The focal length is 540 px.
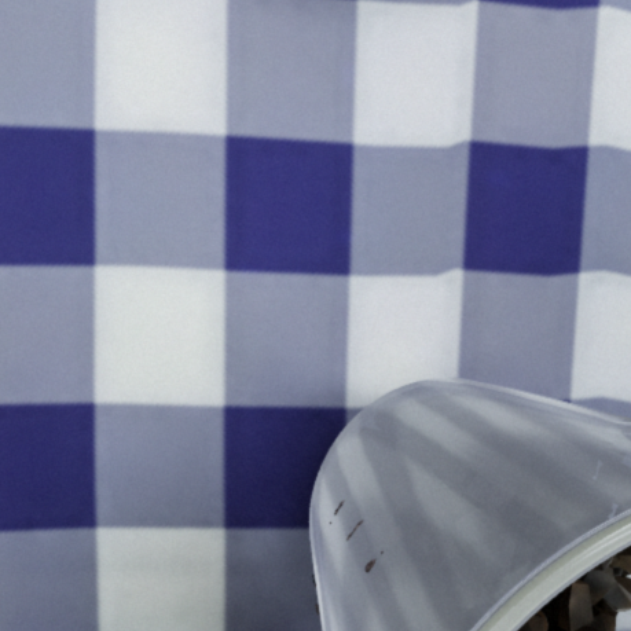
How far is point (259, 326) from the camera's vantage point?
17.9 centimetres

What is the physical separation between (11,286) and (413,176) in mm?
134

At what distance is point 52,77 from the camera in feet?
0.54

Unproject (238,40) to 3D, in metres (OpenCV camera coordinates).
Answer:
(-0.024, -0.086, 0.171)

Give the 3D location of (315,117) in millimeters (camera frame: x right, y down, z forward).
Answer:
(0, -64, 176)

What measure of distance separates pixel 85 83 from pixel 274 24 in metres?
0.06

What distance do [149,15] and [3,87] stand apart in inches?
1.95

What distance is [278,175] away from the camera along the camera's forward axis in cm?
17.6

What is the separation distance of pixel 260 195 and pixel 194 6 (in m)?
0.06

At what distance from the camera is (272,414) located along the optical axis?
7.18 inches

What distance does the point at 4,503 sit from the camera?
0.564 ft

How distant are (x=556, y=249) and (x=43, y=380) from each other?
0.18 m

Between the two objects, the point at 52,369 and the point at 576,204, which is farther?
the point at 576,204

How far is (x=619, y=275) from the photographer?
196 mm

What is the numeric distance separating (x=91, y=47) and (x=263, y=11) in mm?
54

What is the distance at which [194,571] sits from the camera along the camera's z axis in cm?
18.3

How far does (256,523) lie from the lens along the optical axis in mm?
185

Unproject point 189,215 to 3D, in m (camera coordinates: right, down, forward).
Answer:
(-0.041, -0.032, 0.173)

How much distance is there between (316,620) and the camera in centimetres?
19.1
